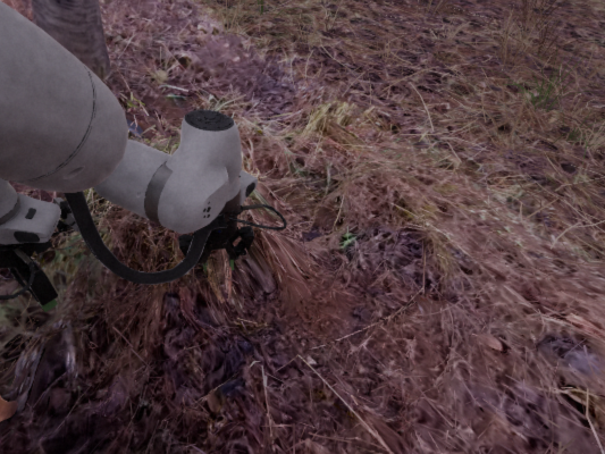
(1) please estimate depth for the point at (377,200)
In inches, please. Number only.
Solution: 43.7
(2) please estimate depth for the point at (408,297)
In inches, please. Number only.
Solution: 36.8
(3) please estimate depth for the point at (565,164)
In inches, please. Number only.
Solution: 52.0
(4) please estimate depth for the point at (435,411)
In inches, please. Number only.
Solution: 29.4
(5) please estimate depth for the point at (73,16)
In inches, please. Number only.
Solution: 45.3
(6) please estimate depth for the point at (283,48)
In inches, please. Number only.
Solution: 66.1
